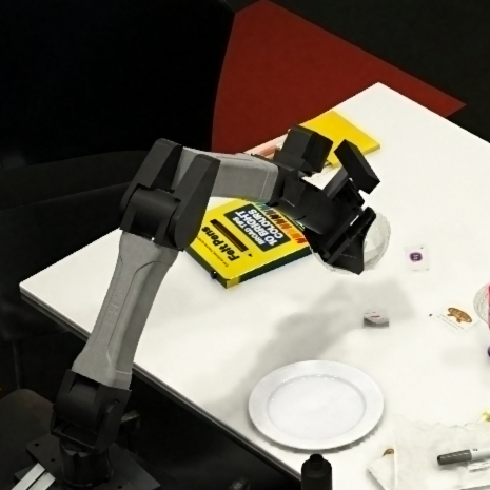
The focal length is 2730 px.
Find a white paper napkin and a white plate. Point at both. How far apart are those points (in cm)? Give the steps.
White paper napkin: pixel (422, 479), depth: about 367.4 cm
White plate: pixel (330, 420), depth: about 379.6 cm
Gap in the image plane: about 14.9 cm
Depth gap = 379.6 - 367.4 = 12.2 cm
Distance = sqrt(gap in the image plane^2 + depth gap^2) = sqrt(14.9^2 + 12.2^2) = 19.3 cm
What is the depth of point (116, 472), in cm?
360.0
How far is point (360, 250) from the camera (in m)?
3.908
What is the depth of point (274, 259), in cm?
406.1
